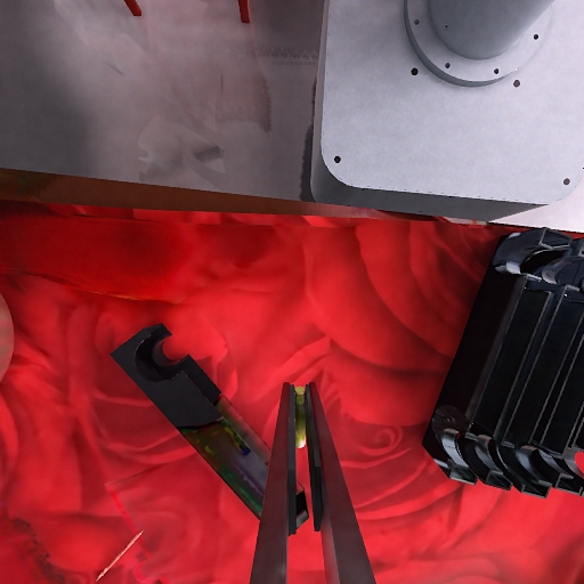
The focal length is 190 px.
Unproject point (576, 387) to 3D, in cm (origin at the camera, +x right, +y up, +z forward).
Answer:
(22.2, -7.4, 14.6)

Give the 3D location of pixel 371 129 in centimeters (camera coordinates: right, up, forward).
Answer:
(14.0, 28.8, 33.1)

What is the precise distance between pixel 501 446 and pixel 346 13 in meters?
0.640

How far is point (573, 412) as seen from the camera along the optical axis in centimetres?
14.4

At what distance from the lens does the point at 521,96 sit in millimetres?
335

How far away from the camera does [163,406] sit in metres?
0.137

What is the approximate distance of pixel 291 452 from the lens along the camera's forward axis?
74 mm

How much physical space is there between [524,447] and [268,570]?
24.1 cm

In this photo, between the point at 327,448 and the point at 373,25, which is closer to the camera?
the point at 327,448

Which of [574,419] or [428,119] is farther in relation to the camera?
[428,119]

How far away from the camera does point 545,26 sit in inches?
12.57

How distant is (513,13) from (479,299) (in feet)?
1.449

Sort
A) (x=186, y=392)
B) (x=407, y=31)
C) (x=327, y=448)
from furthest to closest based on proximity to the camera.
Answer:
(x=407, y=31) → (x=186, y=392) → (x=327, y=448)

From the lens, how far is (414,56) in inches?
12.80

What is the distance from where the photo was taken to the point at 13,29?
607 mm

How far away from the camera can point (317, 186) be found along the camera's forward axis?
41.3 cm

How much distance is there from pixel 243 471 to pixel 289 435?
104 millimetres
